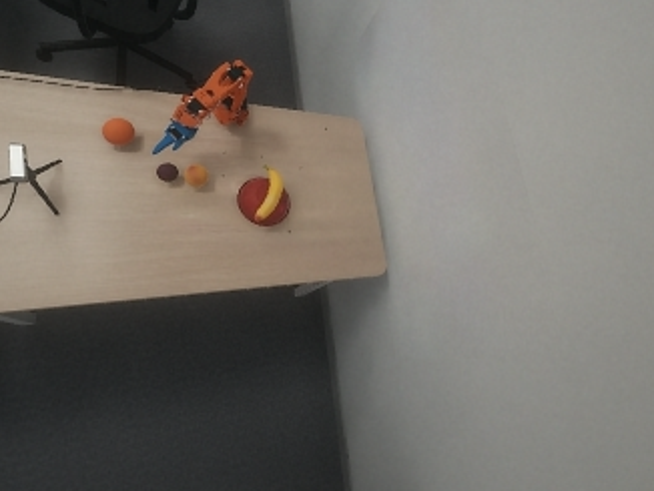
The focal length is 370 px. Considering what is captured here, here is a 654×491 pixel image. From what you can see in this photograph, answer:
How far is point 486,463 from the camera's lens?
3.006 feet

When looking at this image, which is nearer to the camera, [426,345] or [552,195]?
[552,195]

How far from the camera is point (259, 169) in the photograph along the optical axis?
1221 millimetres

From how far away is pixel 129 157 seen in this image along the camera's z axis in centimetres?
109.5

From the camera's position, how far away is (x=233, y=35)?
2.201 m

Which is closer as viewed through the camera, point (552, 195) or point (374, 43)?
point (552, 195)

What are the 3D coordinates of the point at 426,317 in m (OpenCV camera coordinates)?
(0.325, 0.227, 1.133)

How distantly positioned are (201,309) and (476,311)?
126.3 cm

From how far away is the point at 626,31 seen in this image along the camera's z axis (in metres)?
0.570

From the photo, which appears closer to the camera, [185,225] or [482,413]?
[482,413]

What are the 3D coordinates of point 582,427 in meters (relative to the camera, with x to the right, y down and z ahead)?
(0.509, 0.359, 0.672)

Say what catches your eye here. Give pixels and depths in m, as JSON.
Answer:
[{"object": "red bowl", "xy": [259, 185], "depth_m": 1.145}]

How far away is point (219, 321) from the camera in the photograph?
5.805 feet

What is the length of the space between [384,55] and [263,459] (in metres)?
1.744

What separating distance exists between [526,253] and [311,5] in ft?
6.033

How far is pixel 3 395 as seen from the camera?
1.468m

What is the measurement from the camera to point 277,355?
181.5 centimetres

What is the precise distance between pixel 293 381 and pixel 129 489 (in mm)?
713
